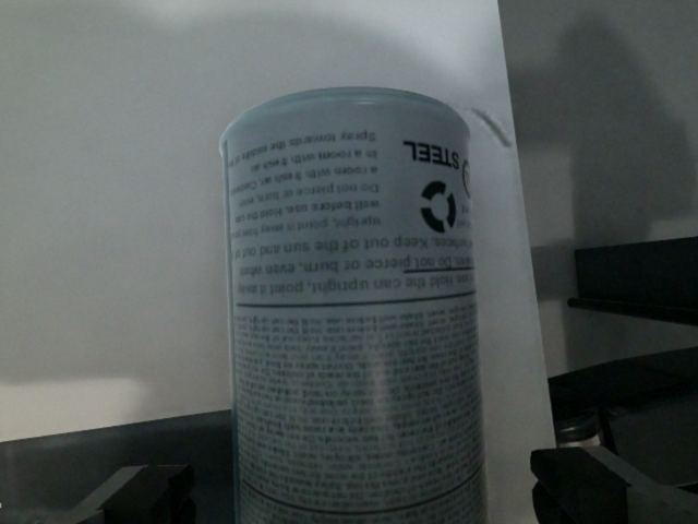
How far are the tips of the gripper jaws from pixel 52,498?
1: 0.031 meters
2: 0.124 meters
3: 0.062 meters
4: 0.016 meters
2
0.075 meters forward along the gripper axis — would that still leave it short of pixel 364,67?
1: Yes
2: No
2
Would moving the gripper 0.03 meters in its pointing direction leave it still before pixel 387,55?
1: Yes
2: No
1
State the lateral offset of pixel 387,55 with respect to the gripper tips.
right 0.011 meters
Tell me the sideways distance I'd have to cover to line up with pixel 364,67.
right 0.003 meters
Report pixel 364,67's offset above or below the gripper's aim line in the gripper's frame.
1: up 0.127 meters
2: down 0.127 meters
1
Say whether I should move up or down, in my camera's view, to point at pixel 387,55.
1: up
2: down
1
